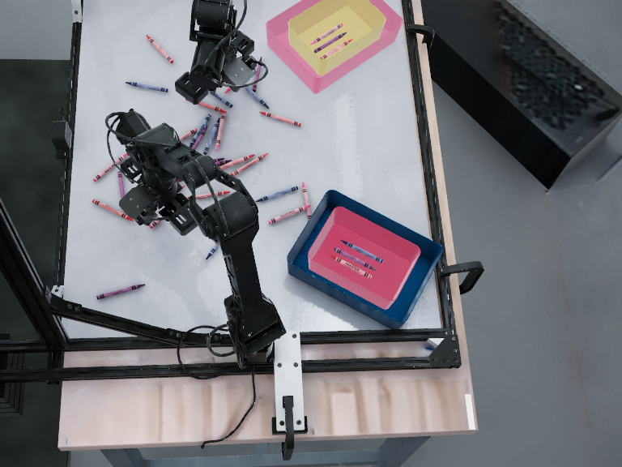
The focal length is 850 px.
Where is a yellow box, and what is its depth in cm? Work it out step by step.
Location: (366, 17)
Endpoints: (298, 53), (372, 4)
Size in the image = sqrt((372 - 298)^2 + (53 - 4)^2) = 89 px
Physical size ≈ 19.9 cm
Distance from the camera = focal length * physical size / size in the image = 850 * 19.9 / 89 = 190.1 cm
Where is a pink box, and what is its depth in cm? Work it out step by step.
Location: (396, 265)
Endpoints: (319, 234), (406, 280)
Size in the image = sqrt((406 - 319)^2 + (280 - 234)^2) = 98 px
Physical size ≈ 19.4 cm
Distance from the camera = focal length * physical size / size in the image = 850 * 19.4 / 98 = 168.3 cm
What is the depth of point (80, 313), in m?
1.391
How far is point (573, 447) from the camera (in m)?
2.344
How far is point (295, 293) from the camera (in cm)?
164.7
